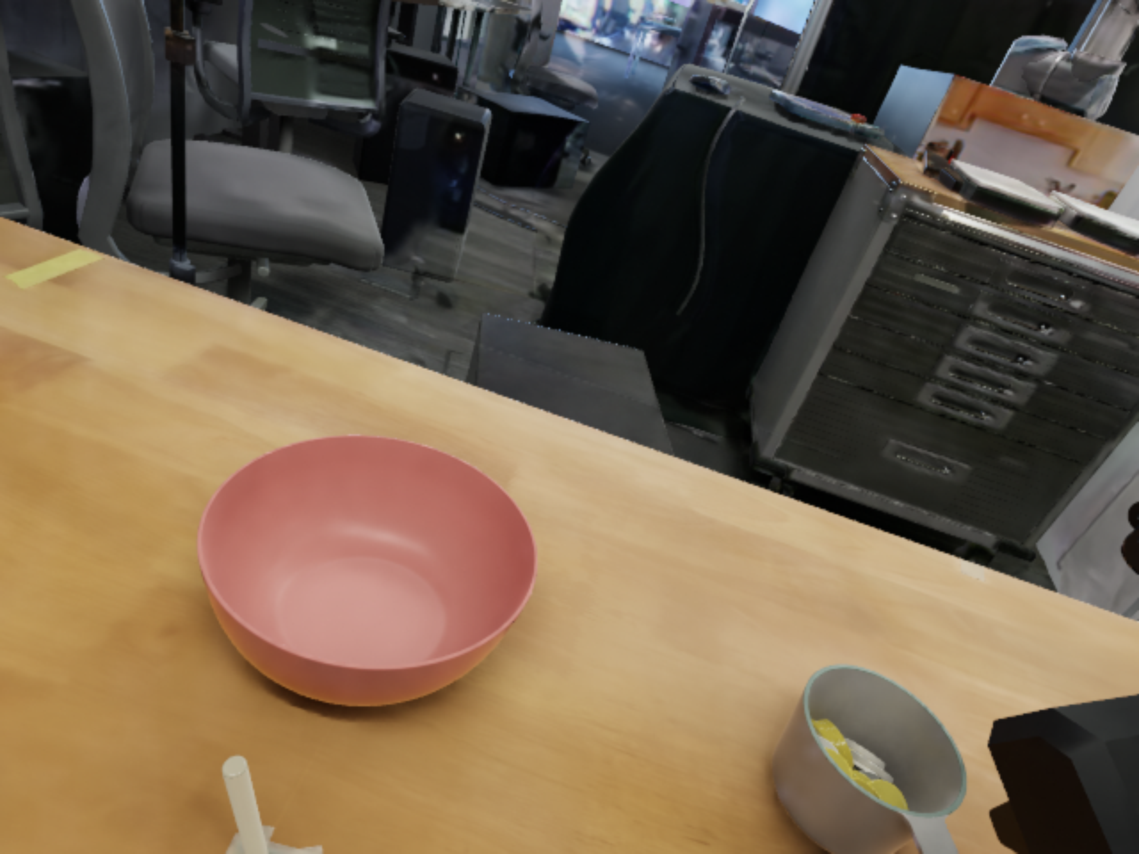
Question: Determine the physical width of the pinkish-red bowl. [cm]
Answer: The breadth of the pinkish-red bowl is about 16.8 cm.

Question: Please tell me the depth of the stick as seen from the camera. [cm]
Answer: The stick sits 26.2 cm from the camera.

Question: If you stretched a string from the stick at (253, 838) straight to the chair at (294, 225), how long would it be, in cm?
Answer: A straight line from the stick at (253, 838) to the chair at (294, 225) would be 131.0 cm long.

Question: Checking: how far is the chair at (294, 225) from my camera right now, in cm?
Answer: The camera is separated from the chair at (294, 225) by 139.0 cm.

